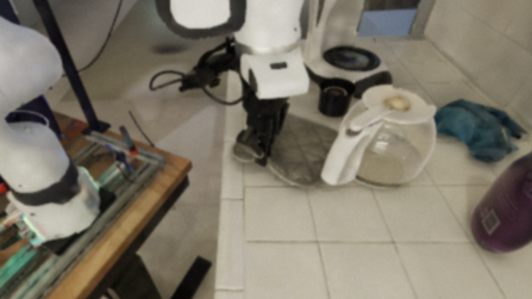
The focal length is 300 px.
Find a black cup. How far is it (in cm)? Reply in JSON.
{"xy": [338, 105], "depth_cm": 65.1}
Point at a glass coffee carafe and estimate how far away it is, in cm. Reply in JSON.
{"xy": [368, 150], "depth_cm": 47.2}
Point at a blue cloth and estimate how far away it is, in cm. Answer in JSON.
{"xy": [486, 131], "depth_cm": 57.1}
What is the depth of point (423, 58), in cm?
85.0
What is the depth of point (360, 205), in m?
0.50
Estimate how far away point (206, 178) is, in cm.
180.2
